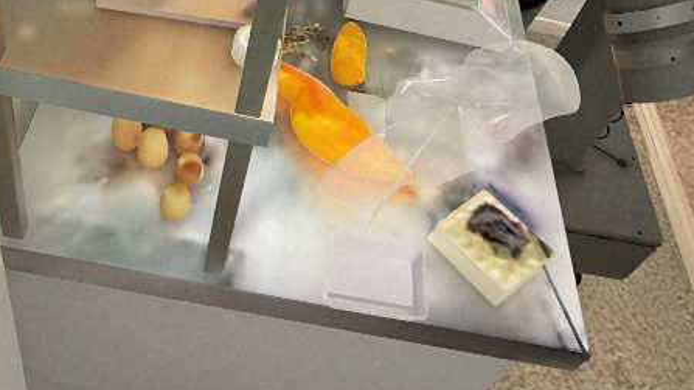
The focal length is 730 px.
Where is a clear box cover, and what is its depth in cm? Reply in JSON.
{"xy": [354, 280], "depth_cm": 97.6}
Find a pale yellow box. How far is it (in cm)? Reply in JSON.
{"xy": [489, 266], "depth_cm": 99.5}
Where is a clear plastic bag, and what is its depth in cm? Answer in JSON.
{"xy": [350, 195], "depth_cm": 101.3}
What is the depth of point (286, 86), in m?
1.14
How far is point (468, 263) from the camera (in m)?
1.00
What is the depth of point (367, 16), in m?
1.30
